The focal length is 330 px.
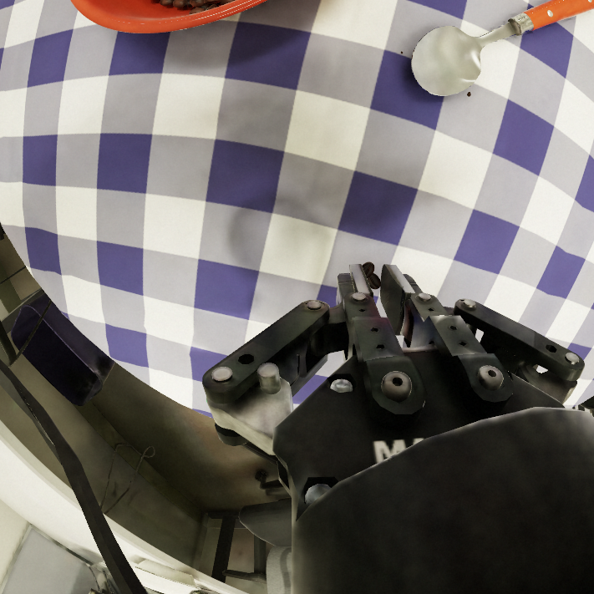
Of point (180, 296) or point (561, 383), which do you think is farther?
point (180, 296)

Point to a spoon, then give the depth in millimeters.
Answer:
(439,70), 143 millimeters

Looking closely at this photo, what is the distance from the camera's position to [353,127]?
0.17 m

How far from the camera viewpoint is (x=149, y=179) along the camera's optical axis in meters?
0.19

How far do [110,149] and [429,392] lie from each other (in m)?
0.23

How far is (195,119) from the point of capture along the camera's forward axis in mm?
173

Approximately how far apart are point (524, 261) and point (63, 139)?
354mm

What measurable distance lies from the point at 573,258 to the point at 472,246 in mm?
104

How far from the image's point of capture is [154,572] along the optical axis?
0.62m

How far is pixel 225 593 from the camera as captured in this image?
0.81 meters

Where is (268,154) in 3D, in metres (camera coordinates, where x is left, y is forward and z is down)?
(0.017, 0.183, -0.085)

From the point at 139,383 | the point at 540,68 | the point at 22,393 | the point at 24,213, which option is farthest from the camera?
the point at 139,383

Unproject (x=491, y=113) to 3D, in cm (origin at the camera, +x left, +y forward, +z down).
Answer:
(-12.2, 15.7, -11.6)

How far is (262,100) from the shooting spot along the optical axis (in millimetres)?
167

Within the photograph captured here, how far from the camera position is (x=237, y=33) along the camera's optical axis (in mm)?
146

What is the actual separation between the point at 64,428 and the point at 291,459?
170.5 centimetres

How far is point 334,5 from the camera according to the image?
0.442ft

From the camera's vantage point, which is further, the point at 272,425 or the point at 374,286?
the point at 374,286
